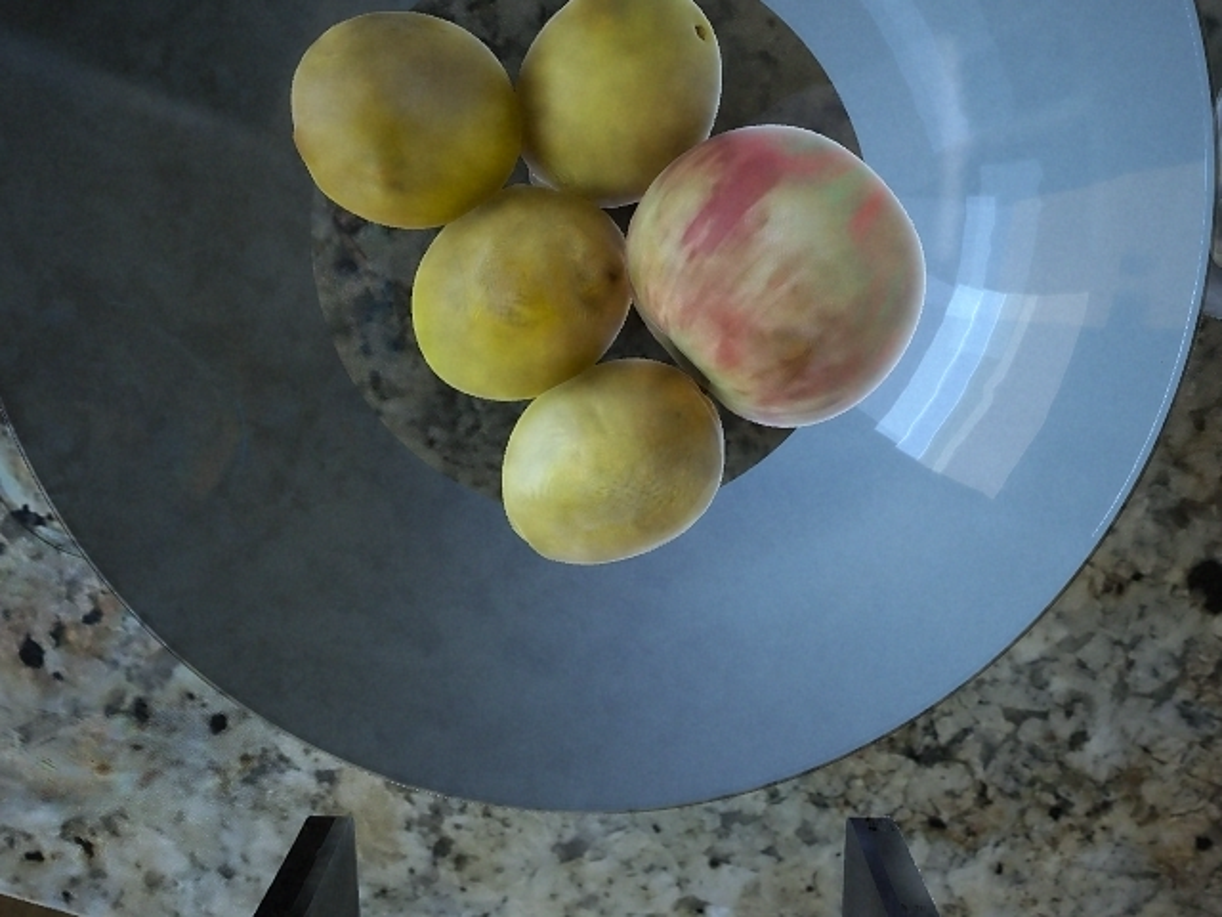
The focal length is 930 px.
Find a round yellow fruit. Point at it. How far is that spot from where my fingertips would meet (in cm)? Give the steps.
Where the fingertips would meet: pixel (601, 829), depth ≈ 16.8 cm
Round yellow fruit: pixel (443, 109), depth ≈ 24.0 cm
Ahead = object depth - fingertip depth = 24.0 - 16.8 = 7.2 cm
Right of the fingertips ≈ -4.1 cm
Down from the fingertips ≈ -15.7 cm
Distance = √(ahead² + right² + down²) = √(7.2² + (-4.1)² + (-15.7)²) = 17.8 cm
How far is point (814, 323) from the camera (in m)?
0.227
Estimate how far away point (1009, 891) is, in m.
0.365
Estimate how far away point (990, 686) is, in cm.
34.9
